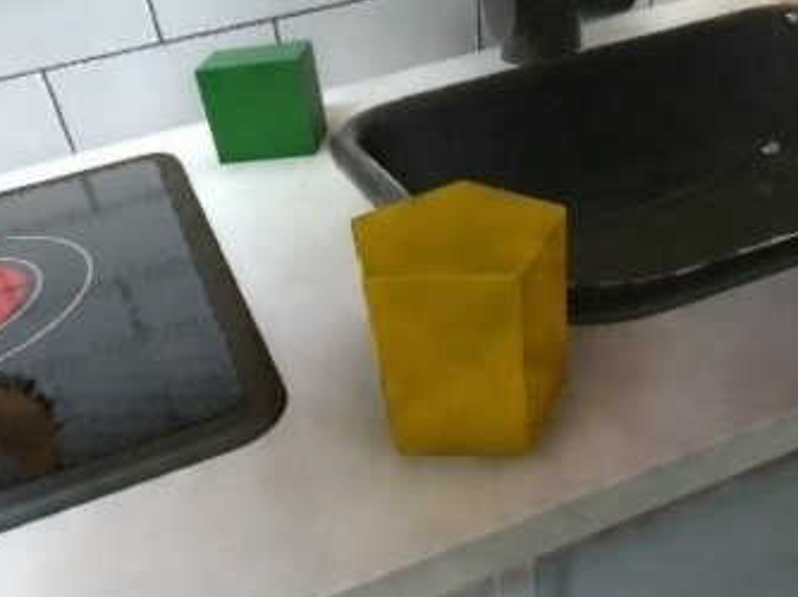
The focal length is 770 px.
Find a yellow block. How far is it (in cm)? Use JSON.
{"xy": [498, 304], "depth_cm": 12.7}
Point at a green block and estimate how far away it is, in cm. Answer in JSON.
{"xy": [266, 111], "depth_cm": 28.5}
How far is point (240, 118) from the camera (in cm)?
28.8
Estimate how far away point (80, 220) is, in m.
0.265
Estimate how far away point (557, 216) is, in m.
0.138
